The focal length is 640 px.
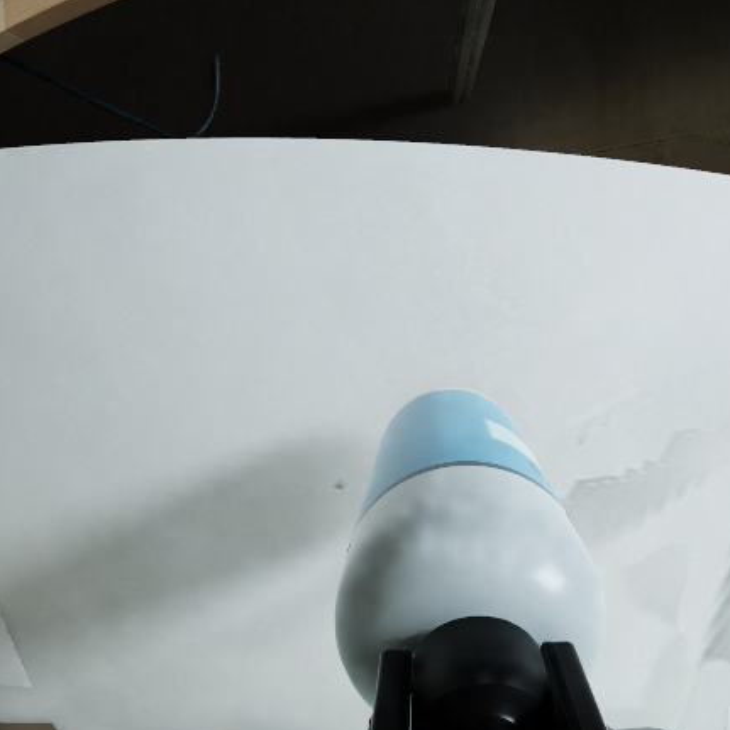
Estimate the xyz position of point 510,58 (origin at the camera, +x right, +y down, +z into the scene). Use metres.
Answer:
(0.238, -0.518, 0.982)

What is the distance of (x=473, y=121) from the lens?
3.298 ft

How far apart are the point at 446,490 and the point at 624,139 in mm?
1025

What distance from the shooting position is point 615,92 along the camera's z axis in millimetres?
972

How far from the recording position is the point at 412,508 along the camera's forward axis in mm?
138

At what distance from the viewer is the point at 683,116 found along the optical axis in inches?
37.99

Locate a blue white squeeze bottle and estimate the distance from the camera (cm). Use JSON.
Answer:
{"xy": [454, 549], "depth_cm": 12.3}

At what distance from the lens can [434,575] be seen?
0.122 m

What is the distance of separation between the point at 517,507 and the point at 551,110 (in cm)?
100.9

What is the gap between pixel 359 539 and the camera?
14.7 centimetres

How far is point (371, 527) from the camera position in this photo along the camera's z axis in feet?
0.476

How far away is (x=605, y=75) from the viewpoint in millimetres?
969

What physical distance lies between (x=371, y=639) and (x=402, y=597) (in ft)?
0.040

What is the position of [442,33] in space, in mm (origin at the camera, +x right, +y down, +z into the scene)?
(123, -562, 986)

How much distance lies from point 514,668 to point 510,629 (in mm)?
14

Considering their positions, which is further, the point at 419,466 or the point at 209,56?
the point at 209,56
